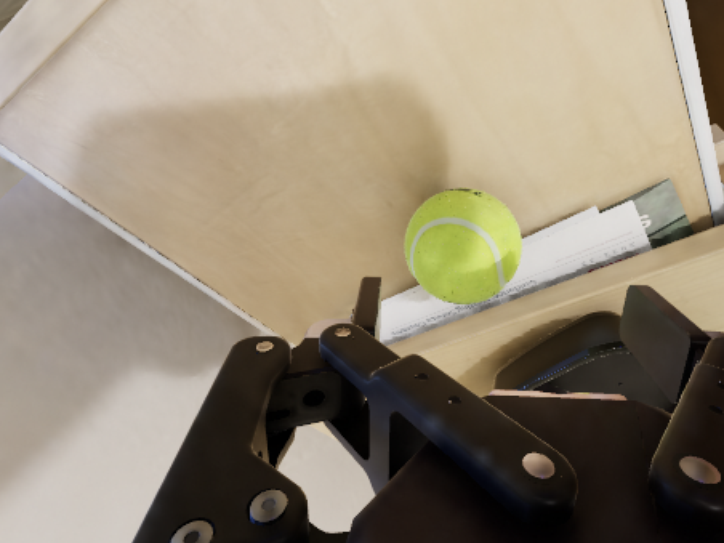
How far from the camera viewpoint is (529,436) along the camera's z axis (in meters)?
0.07

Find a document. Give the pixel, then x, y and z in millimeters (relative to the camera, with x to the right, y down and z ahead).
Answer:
(670, 223), at (200, -32, 259)

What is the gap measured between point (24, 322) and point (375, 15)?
0.34 meters

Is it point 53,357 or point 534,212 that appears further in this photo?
point 53,357

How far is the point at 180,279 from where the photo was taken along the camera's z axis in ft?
1.56

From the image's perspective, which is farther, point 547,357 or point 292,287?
point 292,287

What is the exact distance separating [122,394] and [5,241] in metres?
0.15

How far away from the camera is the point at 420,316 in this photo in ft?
1.13

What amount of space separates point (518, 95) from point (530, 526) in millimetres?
203

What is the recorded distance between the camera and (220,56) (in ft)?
0.70

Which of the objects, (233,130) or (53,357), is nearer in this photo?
(233,130)

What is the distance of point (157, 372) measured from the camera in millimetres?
424

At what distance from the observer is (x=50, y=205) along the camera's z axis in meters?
0.40

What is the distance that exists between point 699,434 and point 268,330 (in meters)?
0.34

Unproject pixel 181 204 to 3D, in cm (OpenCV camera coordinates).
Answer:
(-11.1, -4.5, 29.0)

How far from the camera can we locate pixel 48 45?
8.56 inches

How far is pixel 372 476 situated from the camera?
0.10 metres

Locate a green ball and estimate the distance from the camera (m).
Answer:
(455, 244), 0.218 m

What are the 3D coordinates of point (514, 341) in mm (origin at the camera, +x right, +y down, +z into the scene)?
(114, 49, 312)
